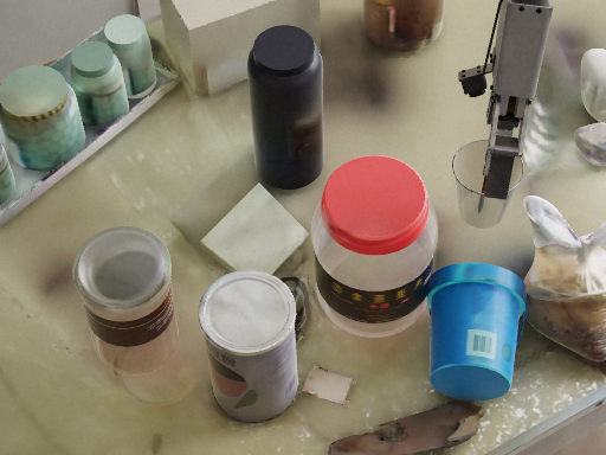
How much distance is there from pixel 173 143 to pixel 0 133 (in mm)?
237

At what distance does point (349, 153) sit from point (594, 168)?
323 mm

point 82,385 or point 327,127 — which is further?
point 327,127

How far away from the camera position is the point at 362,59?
5.884 ft

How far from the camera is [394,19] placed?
68.71 inches

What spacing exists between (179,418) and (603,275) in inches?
20.16

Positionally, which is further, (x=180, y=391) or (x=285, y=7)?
(x=285, y=7)

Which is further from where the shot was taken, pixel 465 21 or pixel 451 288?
pixel 465 21

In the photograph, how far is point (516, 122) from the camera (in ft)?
4.409

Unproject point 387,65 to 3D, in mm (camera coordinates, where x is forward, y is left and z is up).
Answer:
(1786, -119, 227)

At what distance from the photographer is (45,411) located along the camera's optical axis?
1.480 metres

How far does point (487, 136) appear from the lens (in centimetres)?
170.7

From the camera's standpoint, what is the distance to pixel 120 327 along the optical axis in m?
1.409

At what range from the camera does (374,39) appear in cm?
180.0

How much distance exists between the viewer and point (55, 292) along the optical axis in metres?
1.577

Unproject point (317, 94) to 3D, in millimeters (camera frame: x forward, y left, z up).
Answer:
(1537, -18, 161)

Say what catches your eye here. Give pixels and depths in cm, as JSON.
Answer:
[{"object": "black container", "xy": [278, 130], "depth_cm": 156.0}, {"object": "blue tub", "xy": [483, 337], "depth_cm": 141.5}, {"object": "large teal jar", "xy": [51, 123], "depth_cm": 161.5}, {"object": "large clear jar", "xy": [385, 295], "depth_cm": 144.2}, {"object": "purple grey canister", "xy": [238, 302], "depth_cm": 136.8}]

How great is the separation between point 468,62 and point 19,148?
0.630 metres
